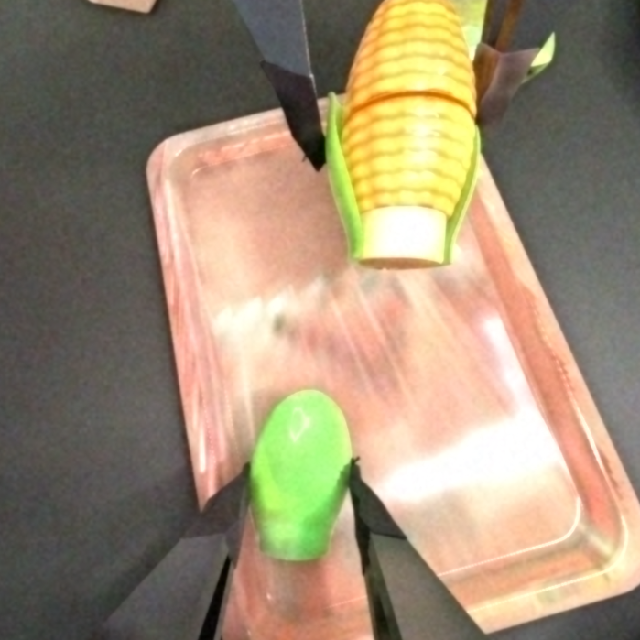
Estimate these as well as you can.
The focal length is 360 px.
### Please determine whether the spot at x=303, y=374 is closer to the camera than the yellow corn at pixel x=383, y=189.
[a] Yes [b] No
b

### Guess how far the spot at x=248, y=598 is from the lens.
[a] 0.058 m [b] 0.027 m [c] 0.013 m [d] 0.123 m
d

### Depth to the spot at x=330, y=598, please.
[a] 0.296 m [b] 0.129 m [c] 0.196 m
b

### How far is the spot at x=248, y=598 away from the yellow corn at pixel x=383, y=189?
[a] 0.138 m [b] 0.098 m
a

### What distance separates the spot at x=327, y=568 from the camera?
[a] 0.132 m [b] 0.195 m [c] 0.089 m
a

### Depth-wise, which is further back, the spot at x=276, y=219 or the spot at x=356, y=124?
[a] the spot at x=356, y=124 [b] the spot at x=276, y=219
b

